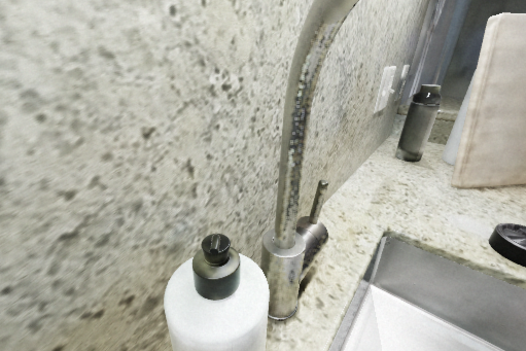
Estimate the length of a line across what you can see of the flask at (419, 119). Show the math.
True size ~ 22.1 cm
Edge pixels: (406, 161), (431, 84)
Size in the image = sqrt((431 - 406)**2 + (161 - 84)**2) = 81 px
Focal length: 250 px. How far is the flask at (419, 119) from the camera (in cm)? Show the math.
Distance from the camera = focal length * true size / size in the image = 250 * 22.1 / 81 = 68.2 cm
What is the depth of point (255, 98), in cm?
24.5
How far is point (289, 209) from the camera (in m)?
0.25
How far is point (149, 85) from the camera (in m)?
0.16
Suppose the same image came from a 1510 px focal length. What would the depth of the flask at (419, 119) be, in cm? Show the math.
Distance from the camera = focal length * true size / size in the image = 1510 * 22.1 / 81 = 412.0 cm
